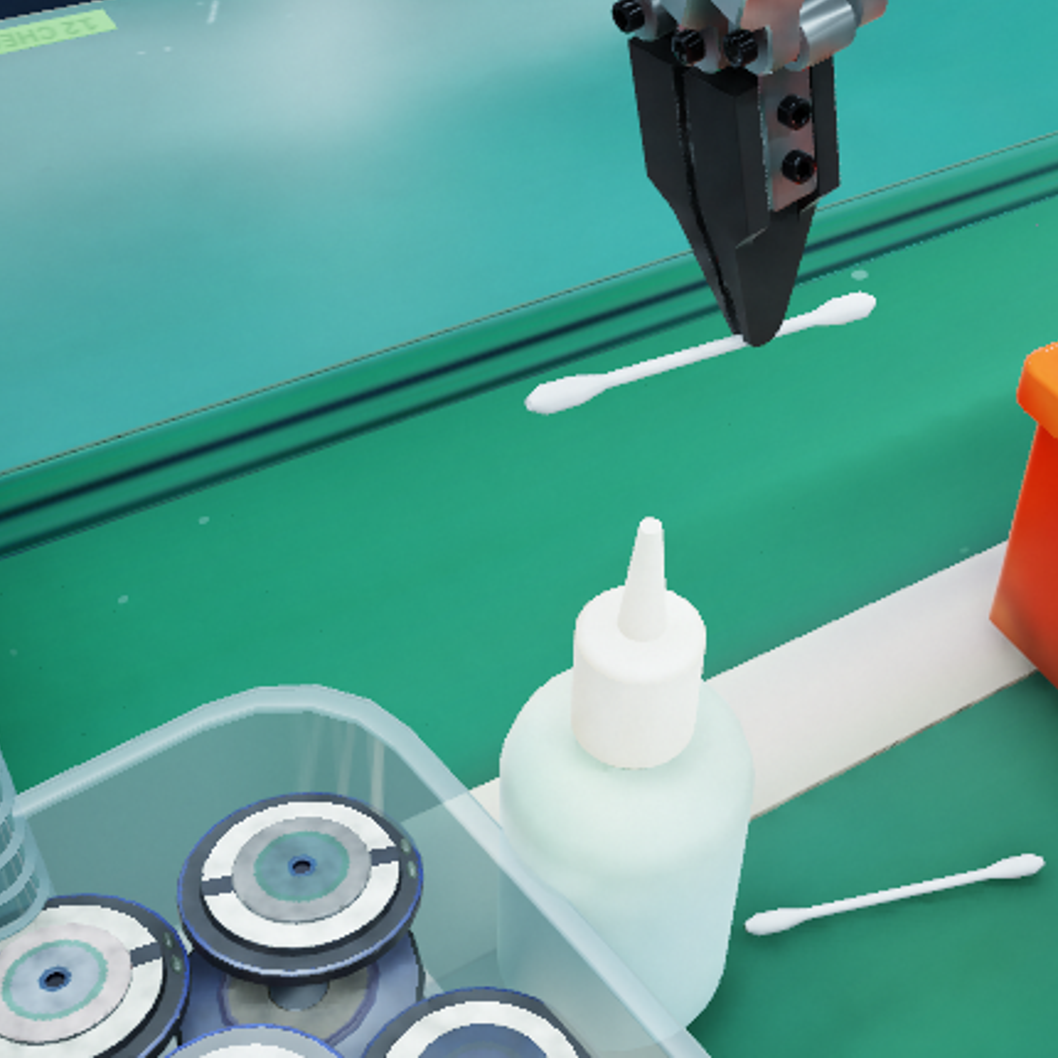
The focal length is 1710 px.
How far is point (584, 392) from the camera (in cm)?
28.1
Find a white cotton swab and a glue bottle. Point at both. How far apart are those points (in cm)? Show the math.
White cotton swab: pixel (579, 389), depth ≈ 28.0 cm
Glue bottle: pixel (611, 731), depth ≈ 32.6 cm
Gap in the image plane ≈ 6.6 cm
Depth gap = 32.6 − 28.0 = 4.6 cm
Straight-line distance = √(gap in the image plane² + depth gap²) = √(6.6² + 4.6²) = 8.0 cm
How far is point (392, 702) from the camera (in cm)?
44.7
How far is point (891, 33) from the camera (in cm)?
75.1
